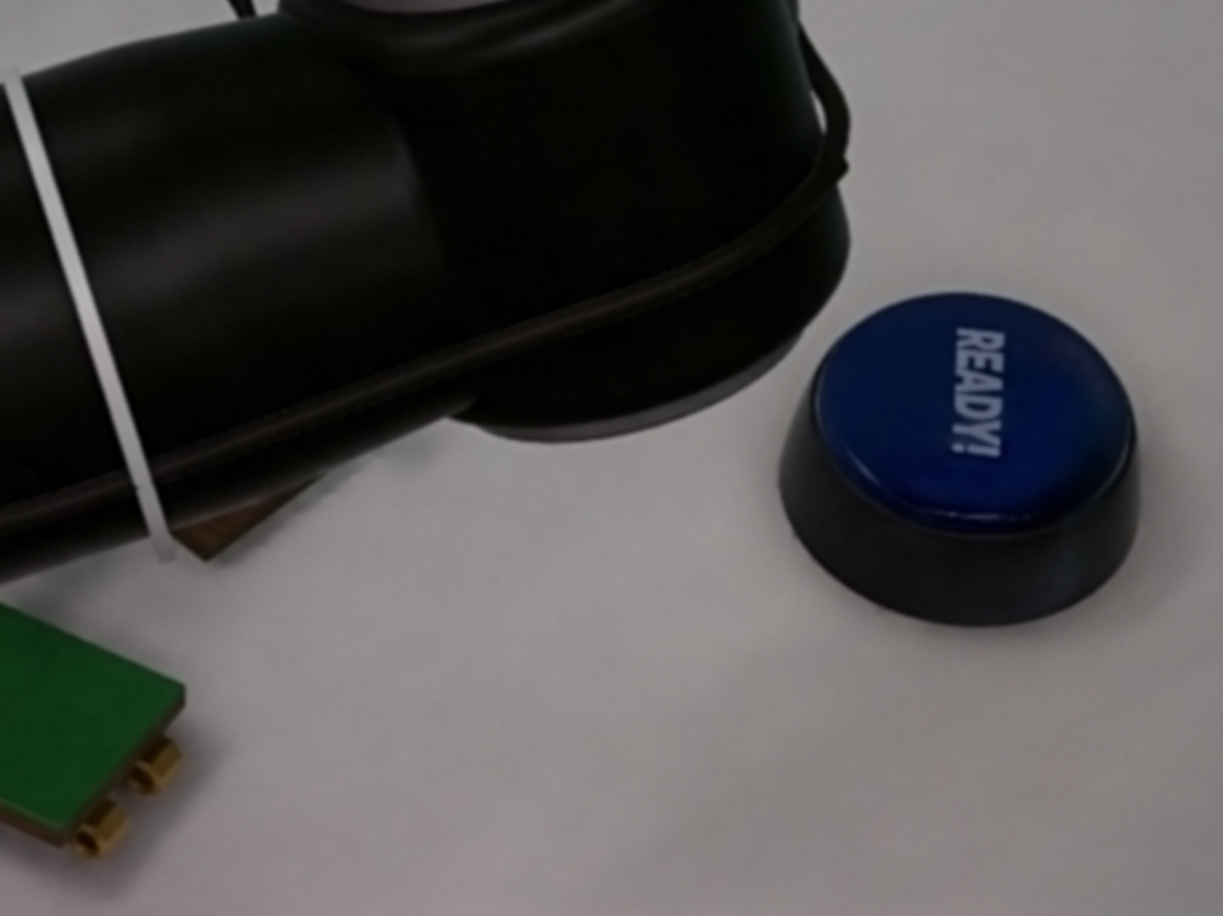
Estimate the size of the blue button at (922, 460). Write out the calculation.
Real span ≈ 8.7 cm
Opposite edges: (778, 460), (1140, 460)
Apparent span = 1140 - 778 = 362 px
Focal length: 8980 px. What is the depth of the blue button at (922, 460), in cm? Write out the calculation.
Depth = focal length · real span / apparent span = 8980 · 8.7 / 362 = 215.8 cm
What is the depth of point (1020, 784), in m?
2.12
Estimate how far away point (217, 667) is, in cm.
213.5
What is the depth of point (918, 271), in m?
2.24
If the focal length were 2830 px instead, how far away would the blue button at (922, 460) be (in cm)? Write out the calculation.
Depth = focal length · real span / apparent span = 2830 · 8.7 / 362 = 68.0 cm
